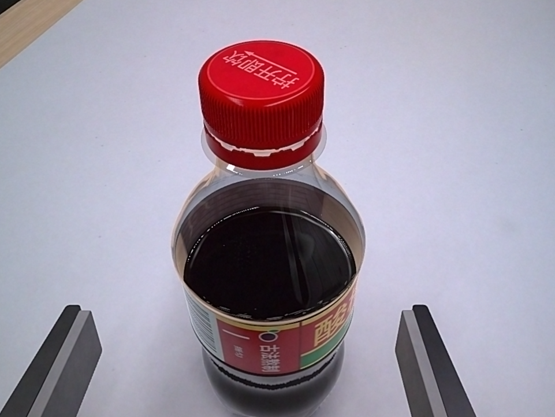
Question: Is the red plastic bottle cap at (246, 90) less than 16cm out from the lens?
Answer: Yes

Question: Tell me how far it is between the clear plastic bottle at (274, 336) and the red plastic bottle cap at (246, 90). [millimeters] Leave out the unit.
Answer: 74

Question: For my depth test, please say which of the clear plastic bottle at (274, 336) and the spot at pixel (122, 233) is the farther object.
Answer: spot at pixel (122, 233)

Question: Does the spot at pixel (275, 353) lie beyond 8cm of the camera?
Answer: Yes

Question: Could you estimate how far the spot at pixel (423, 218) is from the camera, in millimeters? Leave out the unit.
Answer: 295

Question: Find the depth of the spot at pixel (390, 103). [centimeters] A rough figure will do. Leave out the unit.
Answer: 38

